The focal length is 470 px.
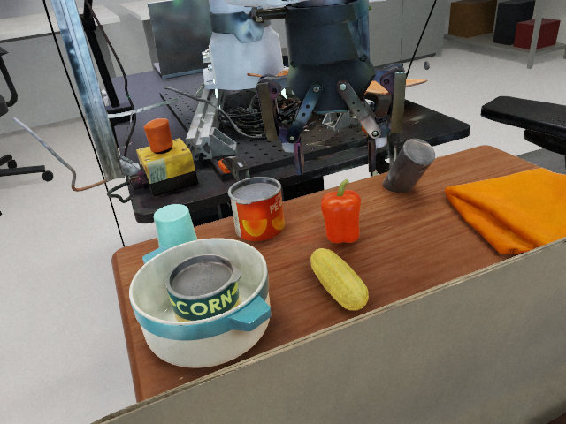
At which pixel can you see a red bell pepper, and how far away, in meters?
(340, 212), 0.525 meters

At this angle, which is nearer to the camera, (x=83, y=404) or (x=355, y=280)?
(x=355, y=280)

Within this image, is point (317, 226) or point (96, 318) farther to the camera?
point (96, 318)

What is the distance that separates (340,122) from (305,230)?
332mm

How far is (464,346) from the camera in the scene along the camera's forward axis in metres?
0.29

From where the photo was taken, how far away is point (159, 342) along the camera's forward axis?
0.40 meters

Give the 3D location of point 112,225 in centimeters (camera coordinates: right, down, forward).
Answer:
(-76.6, 6.2, 211.1)

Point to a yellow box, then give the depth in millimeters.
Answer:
(167,168), 707 millimeters

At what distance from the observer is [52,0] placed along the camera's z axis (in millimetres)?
648

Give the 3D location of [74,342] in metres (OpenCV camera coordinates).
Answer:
(-0.669, 0.419, 1.507)

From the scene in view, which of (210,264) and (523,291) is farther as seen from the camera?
(210,264)

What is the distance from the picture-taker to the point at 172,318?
0.47 m

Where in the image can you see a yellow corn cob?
[348,291]

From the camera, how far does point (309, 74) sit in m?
0.44

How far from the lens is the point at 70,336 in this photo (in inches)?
60.33

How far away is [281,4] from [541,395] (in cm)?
40.5

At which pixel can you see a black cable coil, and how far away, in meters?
(251, 116), 0.850 meters

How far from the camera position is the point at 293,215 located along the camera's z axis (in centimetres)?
62.2

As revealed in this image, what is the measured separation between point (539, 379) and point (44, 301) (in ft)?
5.55

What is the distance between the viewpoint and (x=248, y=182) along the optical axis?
60.1 centimetres

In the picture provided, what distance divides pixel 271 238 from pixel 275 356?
0.38 meters
